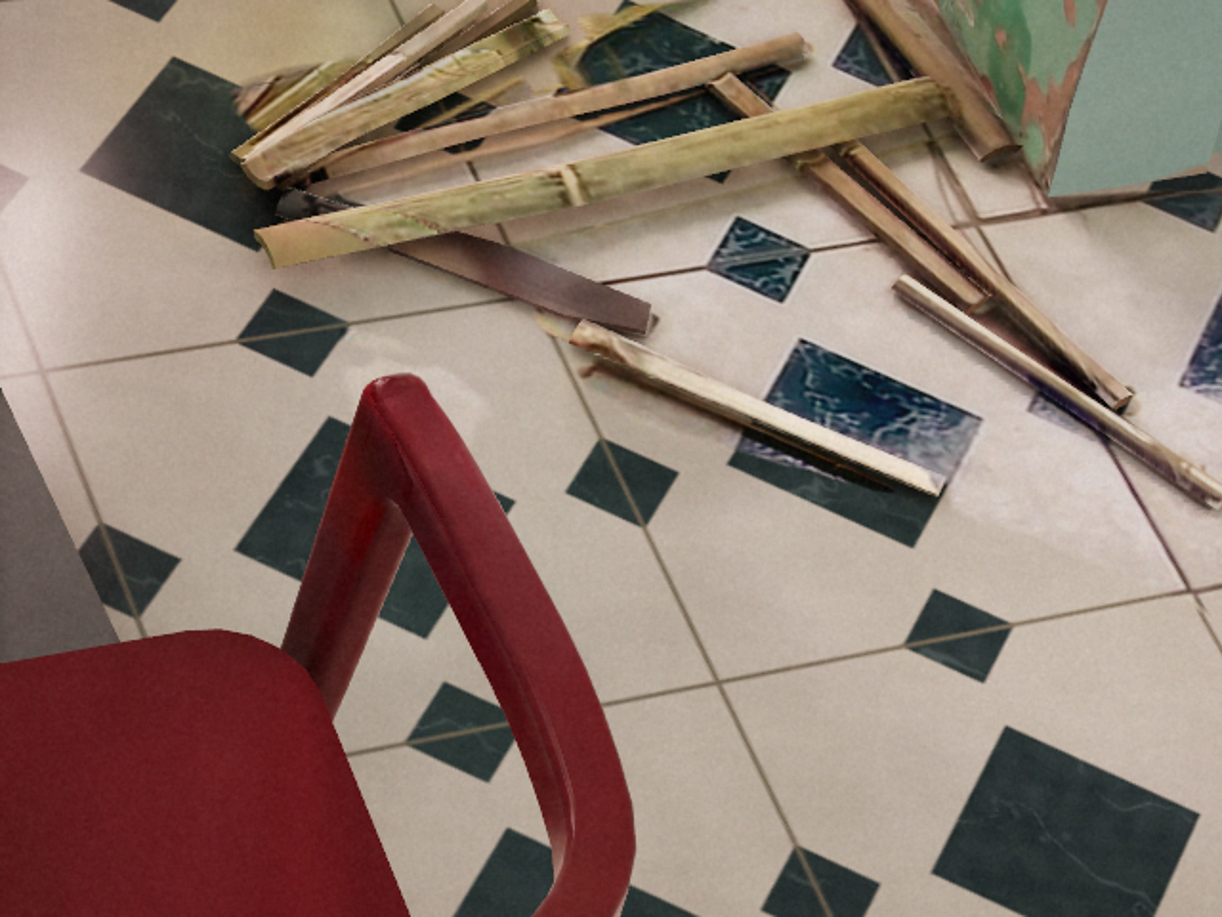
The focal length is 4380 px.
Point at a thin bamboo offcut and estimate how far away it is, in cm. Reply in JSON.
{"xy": [1201, 490], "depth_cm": 260.8}
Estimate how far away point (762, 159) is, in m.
2.71
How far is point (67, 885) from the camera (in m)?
1.94
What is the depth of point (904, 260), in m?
2.69
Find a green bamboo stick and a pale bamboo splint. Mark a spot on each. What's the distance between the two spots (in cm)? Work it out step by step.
Green bamboo stick: pixel (730, 136), depth ~ 270.9 cm
Pale bamboo splint: pixel (711, 390), depth ~ 258.3 cm
Gap across the image ~ 15.9 cm
Depth gap = 270.9 - 258.3 = 12.6 cm
Total distance = sqrt(gap across the image**2 + depth gap**2) = sqrt(15.9**2 + 12.6**2) = 20.3 cm
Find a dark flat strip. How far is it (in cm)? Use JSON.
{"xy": [506, 262], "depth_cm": 262.3}
